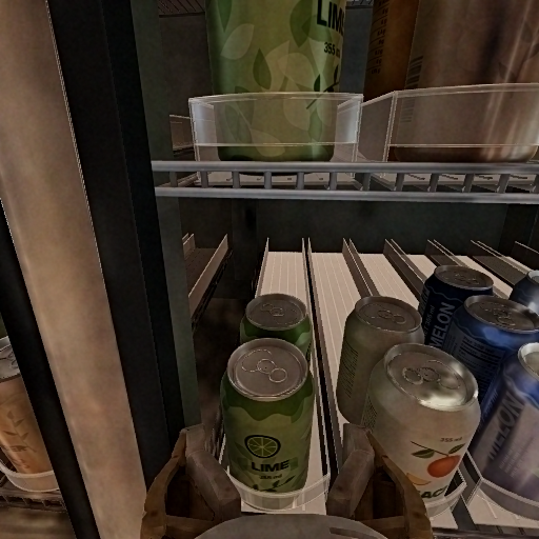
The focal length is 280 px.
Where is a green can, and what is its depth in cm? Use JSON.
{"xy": [276, 432], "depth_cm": 16.8}
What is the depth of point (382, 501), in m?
0.119
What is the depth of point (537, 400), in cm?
17.6
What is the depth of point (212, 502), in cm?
10.1
